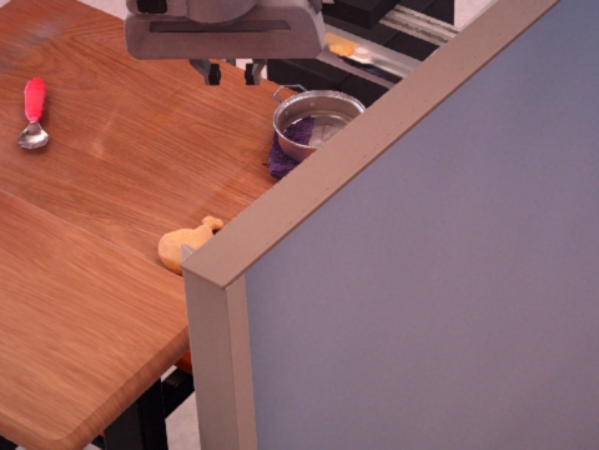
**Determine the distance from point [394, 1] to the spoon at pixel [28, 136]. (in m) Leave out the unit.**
0.46

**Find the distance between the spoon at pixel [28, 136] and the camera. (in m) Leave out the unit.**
2.00

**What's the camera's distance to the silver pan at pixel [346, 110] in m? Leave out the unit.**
1.98

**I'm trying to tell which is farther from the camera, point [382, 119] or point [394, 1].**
point [394, 1]

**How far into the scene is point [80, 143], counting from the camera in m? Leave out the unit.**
1.99

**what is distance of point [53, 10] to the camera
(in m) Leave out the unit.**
2.19

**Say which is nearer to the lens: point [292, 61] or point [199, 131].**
point [199, 131]

